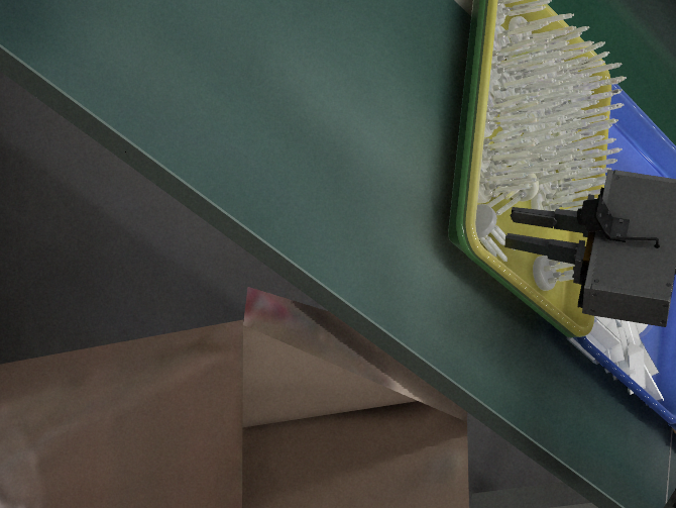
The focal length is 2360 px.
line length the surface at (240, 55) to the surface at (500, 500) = 5.7 ft.
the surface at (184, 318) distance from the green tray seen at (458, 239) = 3.1 ft.
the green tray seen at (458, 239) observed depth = 7.6 ft.
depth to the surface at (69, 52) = 6.3 ft.
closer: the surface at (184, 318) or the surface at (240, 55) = The surface at (240, 55).
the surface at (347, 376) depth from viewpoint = 7.7 ft.
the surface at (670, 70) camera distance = 10.1 ft.
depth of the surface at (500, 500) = 12.1 ft.
